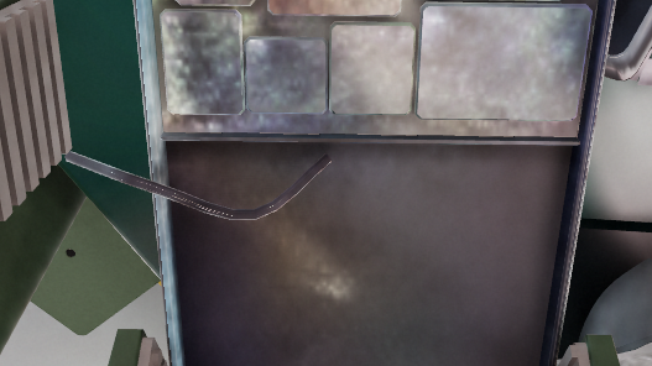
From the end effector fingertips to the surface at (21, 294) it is 35.6 cm.
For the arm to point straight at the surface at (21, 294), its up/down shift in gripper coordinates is 19.5 cm down.
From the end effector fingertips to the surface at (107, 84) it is 20.5 cm.
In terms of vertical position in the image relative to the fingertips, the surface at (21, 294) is further down.
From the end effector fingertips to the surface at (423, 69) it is 1.2 cm.
